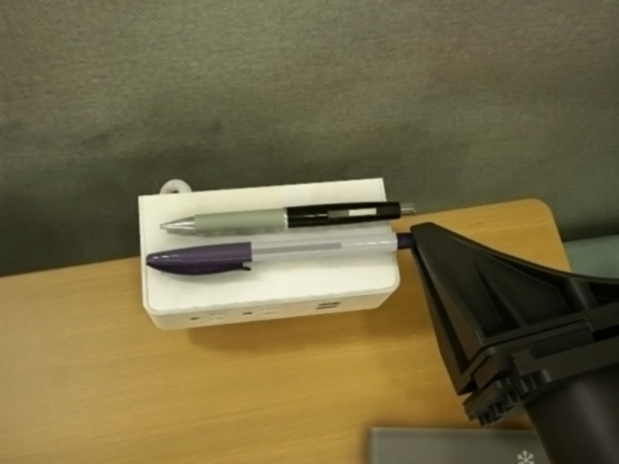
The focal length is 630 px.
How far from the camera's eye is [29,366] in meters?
0.39

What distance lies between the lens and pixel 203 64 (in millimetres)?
399

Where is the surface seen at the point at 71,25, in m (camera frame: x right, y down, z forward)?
(-0.132, -0.114, 0.348)

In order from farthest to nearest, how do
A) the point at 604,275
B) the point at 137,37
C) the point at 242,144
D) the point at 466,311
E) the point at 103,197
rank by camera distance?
the point at 604,275 → the point at 103,197 → the point at 242,144 → the point at 137,37 → the point at 466,311

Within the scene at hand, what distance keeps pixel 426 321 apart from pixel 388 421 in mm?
72

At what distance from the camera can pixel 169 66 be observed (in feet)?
1.29

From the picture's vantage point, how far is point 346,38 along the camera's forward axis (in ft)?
1.32

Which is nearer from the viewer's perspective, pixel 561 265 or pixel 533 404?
pixel 533 404

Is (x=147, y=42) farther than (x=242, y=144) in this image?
No

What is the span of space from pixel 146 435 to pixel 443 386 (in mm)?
191

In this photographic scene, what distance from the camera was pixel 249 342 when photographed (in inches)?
16.09

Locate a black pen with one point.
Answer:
(345, 213)

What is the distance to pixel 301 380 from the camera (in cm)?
40.4

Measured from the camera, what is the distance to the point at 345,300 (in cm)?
35.1

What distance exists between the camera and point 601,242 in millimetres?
818

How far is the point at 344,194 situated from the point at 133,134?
0.597 feet

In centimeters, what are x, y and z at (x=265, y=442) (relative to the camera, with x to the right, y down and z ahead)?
(-2.7, 13.0, 38.9)

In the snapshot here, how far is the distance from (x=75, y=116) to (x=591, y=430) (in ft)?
1.17

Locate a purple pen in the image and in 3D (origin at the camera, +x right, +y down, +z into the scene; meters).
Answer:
[161, 261], at (-0.076, 0.015, 0.323)
